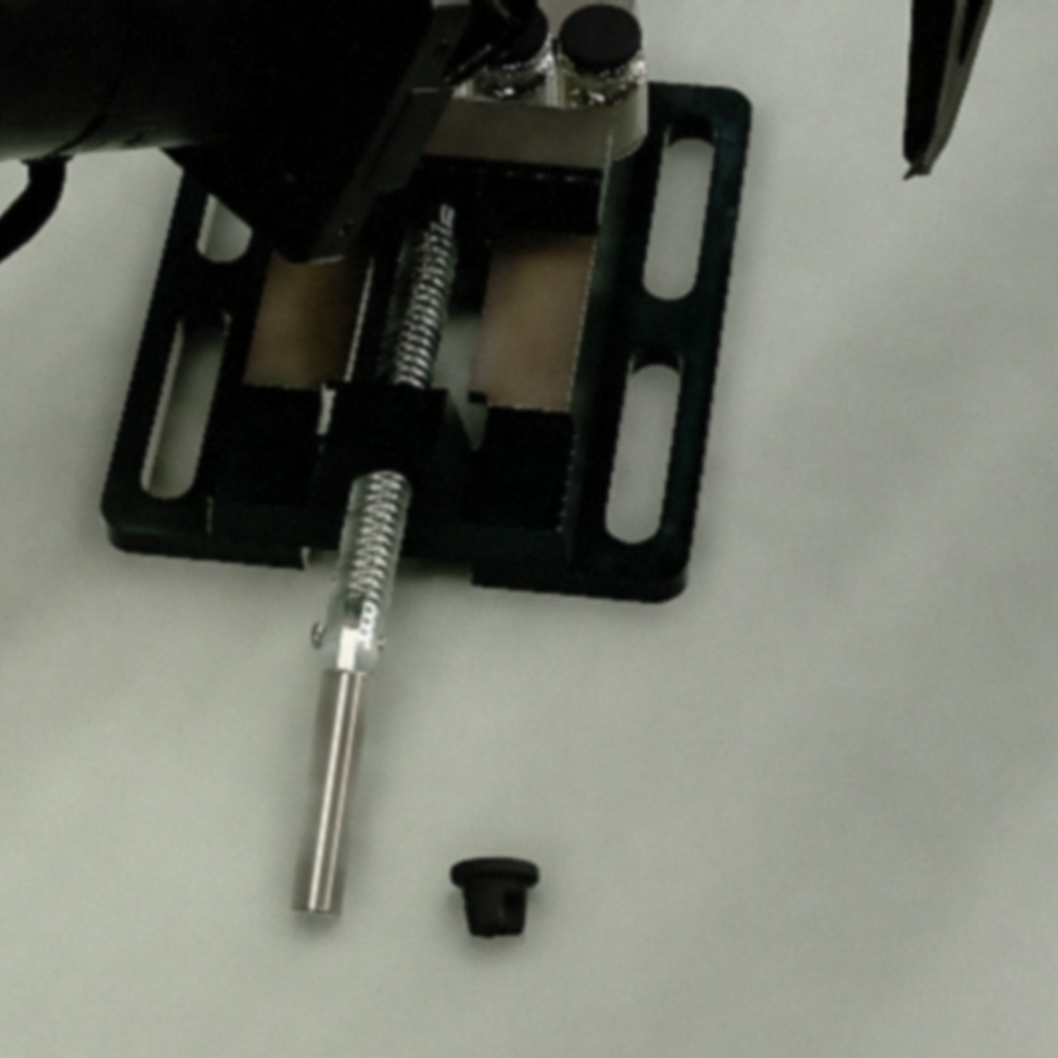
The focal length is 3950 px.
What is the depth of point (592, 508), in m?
0.896
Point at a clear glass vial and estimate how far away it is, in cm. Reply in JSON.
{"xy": [589, 90], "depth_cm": 91.8}
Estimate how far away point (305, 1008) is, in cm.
83.8
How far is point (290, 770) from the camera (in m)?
0.874
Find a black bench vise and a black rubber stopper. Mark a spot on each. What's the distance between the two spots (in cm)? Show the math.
Black bench vise: at (452, 498), depth: about 87.5 cm
Black rubber stopper: at (589, 46), depth: about 91.0 cm
Difference across the image: about 11.0 cm
Depth difference = 91.0 - 87.5 = 3.5 cm
Total distance = sqrt(difference across the image^2 + depth difference^2) = sqrt(11.0^2 + 3.5^2) = 11.5 cm
